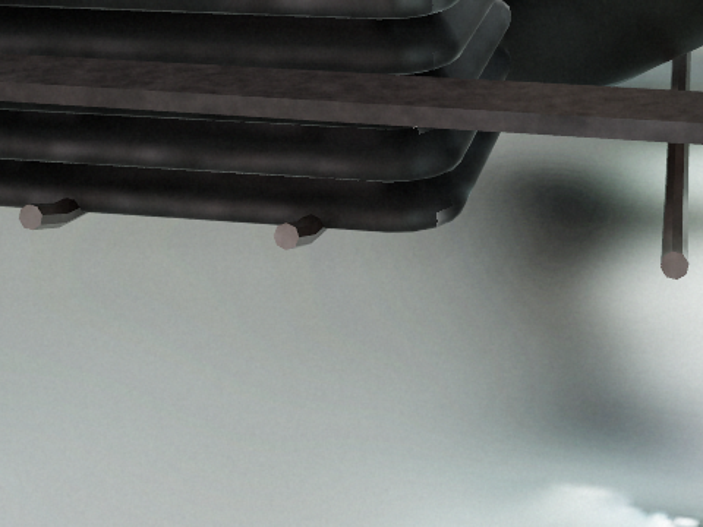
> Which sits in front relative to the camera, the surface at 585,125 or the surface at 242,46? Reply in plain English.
The surface at 585,125 is nearer the lens.
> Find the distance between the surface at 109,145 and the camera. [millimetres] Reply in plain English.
Looks like 257 mm.
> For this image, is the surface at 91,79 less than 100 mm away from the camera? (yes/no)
No.
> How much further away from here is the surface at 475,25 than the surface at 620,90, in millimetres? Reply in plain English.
Estimated 42 mm.
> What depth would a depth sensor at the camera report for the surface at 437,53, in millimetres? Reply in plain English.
Somewhere near 239 mm.
